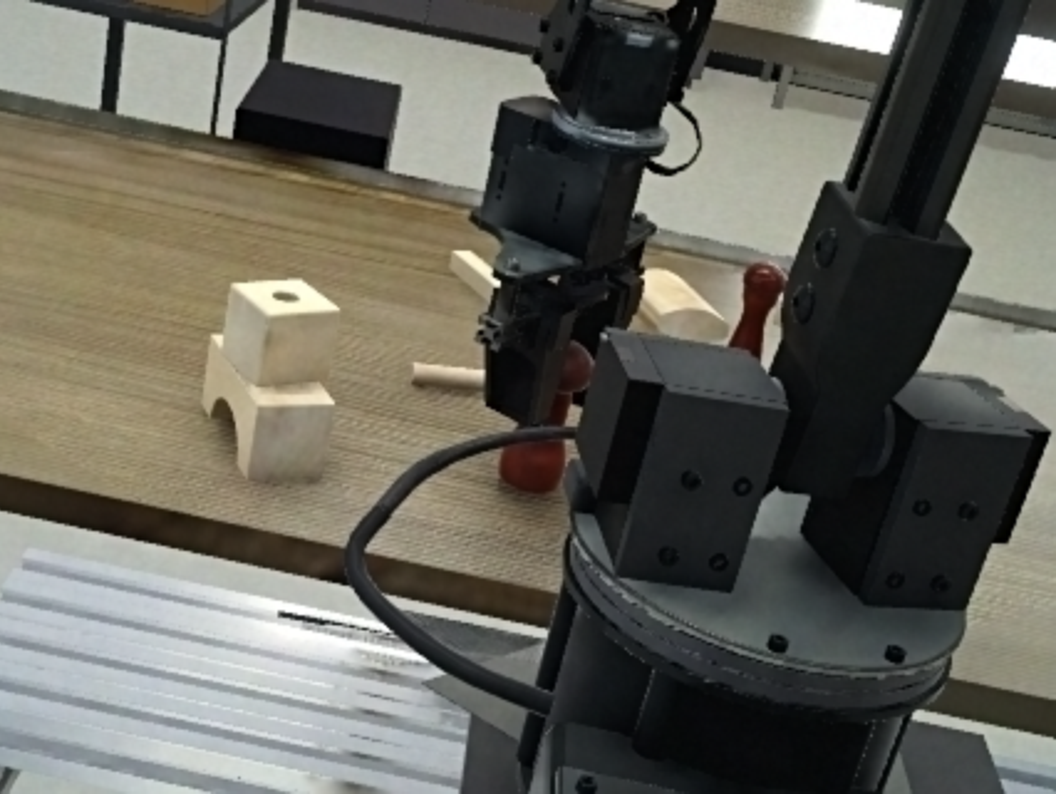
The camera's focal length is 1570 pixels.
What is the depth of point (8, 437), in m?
0.550
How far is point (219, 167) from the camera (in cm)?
87.7
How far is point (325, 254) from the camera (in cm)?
78.0
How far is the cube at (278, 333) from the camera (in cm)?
57.0
